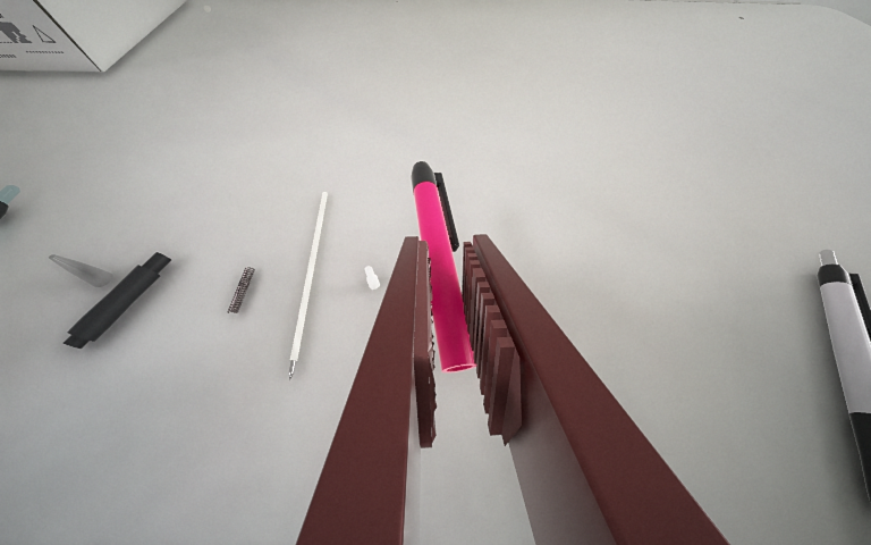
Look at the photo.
Query: how far left right up down to get on the small metal spring at (244, 282)
A rough figure will do.
Result: Needs 9 cm to the left and 3 cm down to point at the small metal spring at (244, 282).
Query: Am I to the right of the white ink refill at (322, 208), meaning I should slide left? Reply YES or NO.
Result: YES.
Query: Estimate the distance between the camera and the small metal spring at (244, 282). A rough figure will do.
Result: Its depth is about 13 cm.
Query: If the gripper moves 7 cm in the direction it points, is it still short of the white ink refill at (322, 208), or not? Reply YES or NO.
Result: YES.
